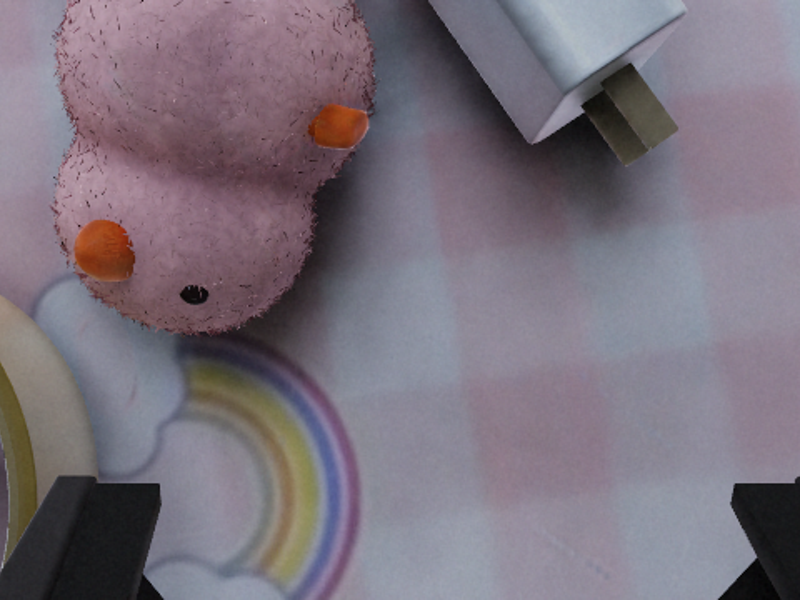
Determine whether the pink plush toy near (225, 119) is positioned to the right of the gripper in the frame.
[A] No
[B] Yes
A

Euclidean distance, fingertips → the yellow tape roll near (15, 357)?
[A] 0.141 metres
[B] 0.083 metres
B

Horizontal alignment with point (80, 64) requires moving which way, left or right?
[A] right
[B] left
B

